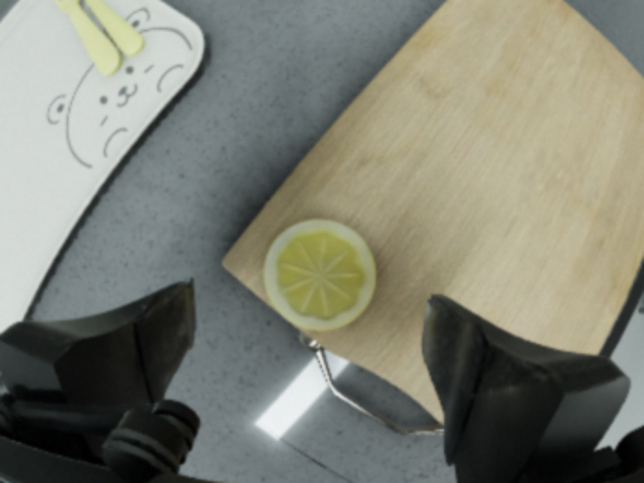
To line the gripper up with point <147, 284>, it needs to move 10.5 centimeters to the left.
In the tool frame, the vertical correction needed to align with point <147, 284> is 3.0 centimeters down.
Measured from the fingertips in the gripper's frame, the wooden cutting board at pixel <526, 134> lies 13.1 centimeters to the right, 5.8 centimeters up and 9.6 centimeters forward.
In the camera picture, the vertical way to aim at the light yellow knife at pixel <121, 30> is up.
